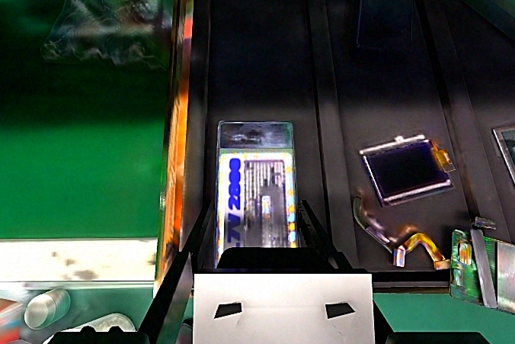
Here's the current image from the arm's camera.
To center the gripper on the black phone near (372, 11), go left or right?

Right for the black phone near (372, 11).

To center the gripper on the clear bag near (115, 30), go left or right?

Left for the clear bag near (115, 30).

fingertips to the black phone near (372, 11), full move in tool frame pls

Move the gripper 12.6 cm to the right, 16.3 cm up and 12.2 cm forward.

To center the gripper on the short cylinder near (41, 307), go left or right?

Left for the short cylinder near (41, 307).

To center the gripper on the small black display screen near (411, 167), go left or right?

Right for the small black display screen near (411, 167).

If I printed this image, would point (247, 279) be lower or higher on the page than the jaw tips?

In the image, point (247, 279) appears lower than the jaw tips.

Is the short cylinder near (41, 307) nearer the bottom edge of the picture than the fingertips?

Yes.

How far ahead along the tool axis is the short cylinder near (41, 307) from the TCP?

1.7 cm from the fingertips.

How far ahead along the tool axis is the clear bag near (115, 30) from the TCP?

Roughly 19.9 cm.

